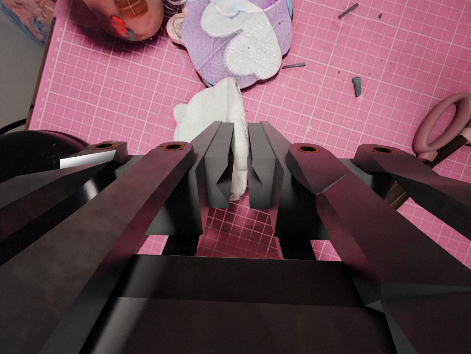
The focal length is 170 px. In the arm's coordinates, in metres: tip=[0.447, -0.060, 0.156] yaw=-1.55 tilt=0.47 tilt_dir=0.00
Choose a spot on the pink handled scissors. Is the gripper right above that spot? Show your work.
Pink handled scissors: pixel (459, 98)
Spot straight below the gripper: (240, 150)
Gap right in the image ~ 0.188 m
Gap up in the image ~ 0.047 m
Image right, in the arm's axes = (cos(yaw), sin(yaw)) = (cos(-1.55), sin(-1.55)) = (0.021, -1.000)
Image up, in the arm's axes = (-sin(yaw), cos(yaw)) = (1.000, 0.021)
Move = gap right * image right + gap up * image up = 0.188 * (0.021, -1.000) + 0.047 * (1.000, 0.021) = (0.051, -0.187) m
Goal = tip + move = (0.447, -0.060) + (0.051, -0.187) = (0.498, -0.247) m
Length of the move = sqrt(0.051**2 + (-0.187)**2) = 0.194 m
Lined up (within 0.02 m)? 0.194 >= 0.02, so no
